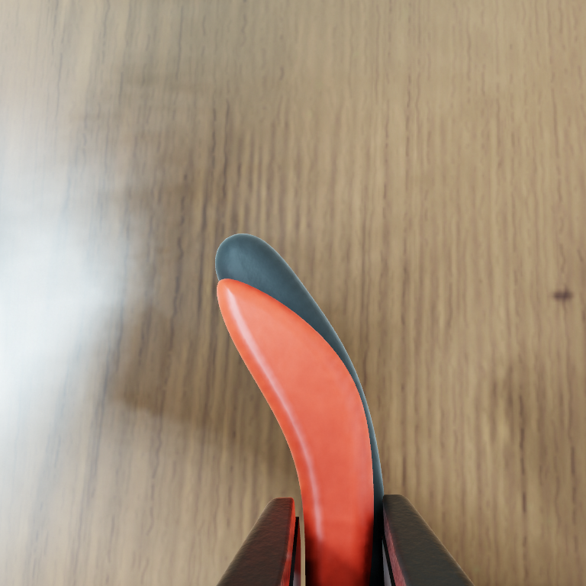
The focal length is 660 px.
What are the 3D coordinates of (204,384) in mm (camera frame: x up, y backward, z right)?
(-25, -177, -24)

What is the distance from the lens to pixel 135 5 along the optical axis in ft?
0.660

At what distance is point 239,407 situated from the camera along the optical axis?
17.5cm

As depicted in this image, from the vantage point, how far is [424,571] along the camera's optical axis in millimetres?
65

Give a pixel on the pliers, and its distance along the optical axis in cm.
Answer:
(308, 411), 8.4 cm

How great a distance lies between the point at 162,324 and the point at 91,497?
5.0cm

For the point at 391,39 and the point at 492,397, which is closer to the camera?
the point at 492,397

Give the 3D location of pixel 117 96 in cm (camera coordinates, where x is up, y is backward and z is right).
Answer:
(5.9, -19.6, -5.3)

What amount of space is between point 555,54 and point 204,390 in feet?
0.436

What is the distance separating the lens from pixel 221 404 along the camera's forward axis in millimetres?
175

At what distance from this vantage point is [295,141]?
0.611 feet

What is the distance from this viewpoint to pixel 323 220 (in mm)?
181

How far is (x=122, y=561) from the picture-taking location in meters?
0.171

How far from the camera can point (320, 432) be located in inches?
3.27

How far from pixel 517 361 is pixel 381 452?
4.2 centimetres

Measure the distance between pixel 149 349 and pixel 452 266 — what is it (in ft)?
0.279

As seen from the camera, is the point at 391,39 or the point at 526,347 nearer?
the point at 526,347
